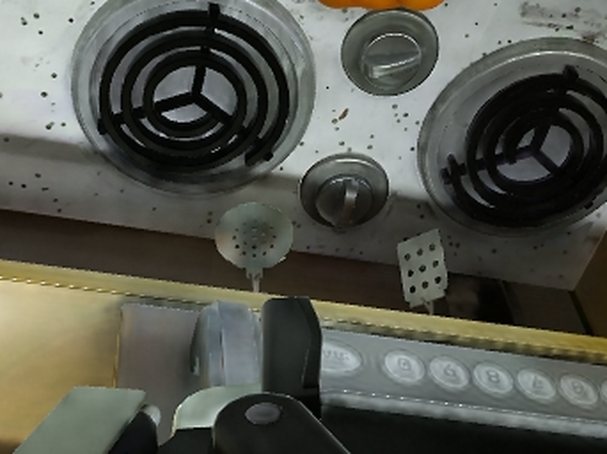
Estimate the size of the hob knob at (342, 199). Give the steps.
Real span ≈ 3.6 cm
Edges: (324, 218), (365, 178)
Apparent span = sqrt((365 - 324)^2 + (218 - 178)^2) = 57 px
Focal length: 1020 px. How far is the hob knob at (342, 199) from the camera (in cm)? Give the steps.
Depth = focal length * real span / apparent span = 1020 * 3.6 / 57 = 64.4 cm
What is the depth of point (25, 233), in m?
0.599
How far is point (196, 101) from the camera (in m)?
0.561
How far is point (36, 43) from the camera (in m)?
0.544
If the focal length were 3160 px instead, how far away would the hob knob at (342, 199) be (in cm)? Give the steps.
Depth = focal length * real span / apparent span = 3160 * 3.6 / 57 = 199.6 cm
